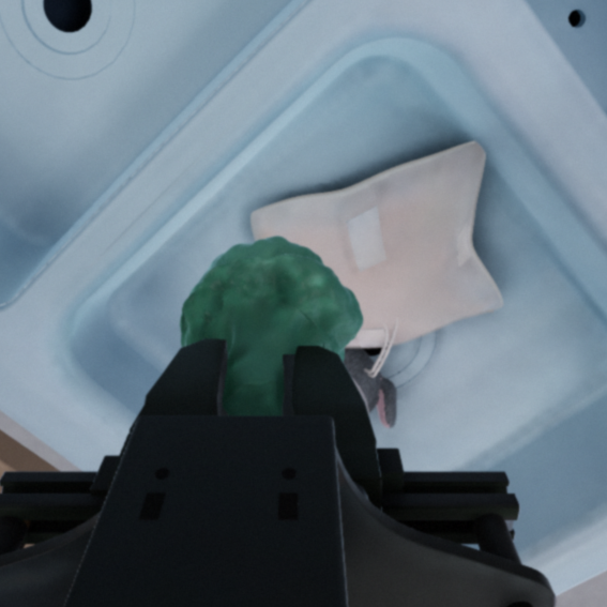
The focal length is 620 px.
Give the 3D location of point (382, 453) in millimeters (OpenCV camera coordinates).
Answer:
(16, 30, 125)

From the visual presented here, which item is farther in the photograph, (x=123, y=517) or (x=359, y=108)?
(x=359, y=108)

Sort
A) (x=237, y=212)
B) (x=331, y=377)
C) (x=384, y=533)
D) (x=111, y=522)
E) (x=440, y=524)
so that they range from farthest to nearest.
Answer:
1. (x=237, y=212)
2. (x=331, y=377)
3. (x=440, y=524)
4. (x=384, y=533)
5. (x=111, y=522)

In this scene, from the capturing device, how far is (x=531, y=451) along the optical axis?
0.960 ft

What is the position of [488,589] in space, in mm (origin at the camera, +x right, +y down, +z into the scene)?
(30, 46, 101)

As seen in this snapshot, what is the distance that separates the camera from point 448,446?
305 mm

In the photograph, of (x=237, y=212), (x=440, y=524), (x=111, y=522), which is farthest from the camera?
(x=237, y=212)

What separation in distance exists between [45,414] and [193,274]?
8.0 centimetres

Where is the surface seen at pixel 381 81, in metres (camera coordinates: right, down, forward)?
(0.029, -0.082, 0.230)

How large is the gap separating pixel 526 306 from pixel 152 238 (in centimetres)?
16.2

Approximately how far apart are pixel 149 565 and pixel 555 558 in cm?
24.6

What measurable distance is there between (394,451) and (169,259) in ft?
0.54

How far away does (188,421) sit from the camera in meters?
0.09

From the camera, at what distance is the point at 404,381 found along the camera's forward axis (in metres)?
0.29

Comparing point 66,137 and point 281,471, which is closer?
point 281,471

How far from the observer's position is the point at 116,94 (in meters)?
0.23

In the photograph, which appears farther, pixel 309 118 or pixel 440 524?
pixel 309 118

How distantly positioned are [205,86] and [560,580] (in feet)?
0.82

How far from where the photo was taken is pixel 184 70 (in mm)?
228

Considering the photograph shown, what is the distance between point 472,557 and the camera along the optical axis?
0.10 meters

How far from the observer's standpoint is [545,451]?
0.943 feet

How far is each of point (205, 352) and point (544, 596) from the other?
86mm

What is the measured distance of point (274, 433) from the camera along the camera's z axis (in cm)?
8.2
